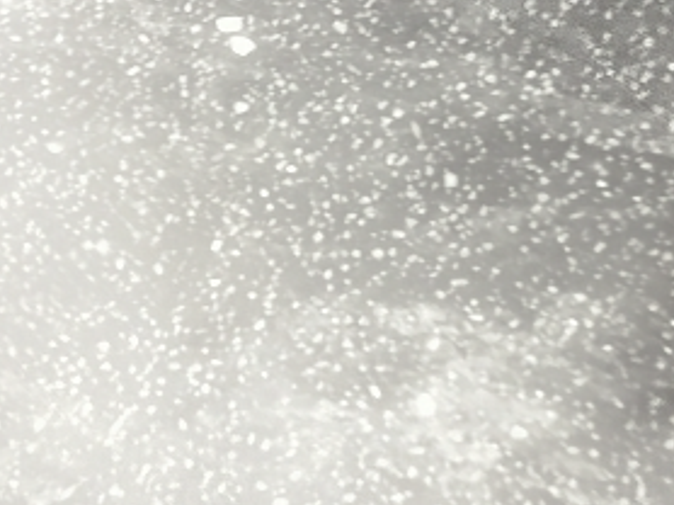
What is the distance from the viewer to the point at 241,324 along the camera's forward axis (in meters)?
0.771

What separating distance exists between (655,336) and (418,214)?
0.209 ft

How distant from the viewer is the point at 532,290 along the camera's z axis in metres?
0.766

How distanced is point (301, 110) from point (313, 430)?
0.087 m

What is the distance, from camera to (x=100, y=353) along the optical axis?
771 millimetres

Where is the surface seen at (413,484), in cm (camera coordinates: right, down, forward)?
(1.7, 5.0, 74.2)

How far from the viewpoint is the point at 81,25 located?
82.4 cm

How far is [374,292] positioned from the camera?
77.1 cm

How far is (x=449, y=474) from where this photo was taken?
29.23 inches

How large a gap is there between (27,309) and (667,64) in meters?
0.158

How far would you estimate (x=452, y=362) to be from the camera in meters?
0.758

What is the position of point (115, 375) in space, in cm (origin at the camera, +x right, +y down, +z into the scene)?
(-5.0, 2.7, 76.7)

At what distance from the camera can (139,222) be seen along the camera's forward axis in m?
0.790

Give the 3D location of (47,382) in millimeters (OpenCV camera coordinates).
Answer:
(-65, 29, 768)

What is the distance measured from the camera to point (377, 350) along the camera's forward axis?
762 mm

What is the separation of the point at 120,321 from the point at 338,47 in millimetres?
88

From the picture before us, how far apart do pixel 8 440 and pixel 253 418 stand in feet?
0.181
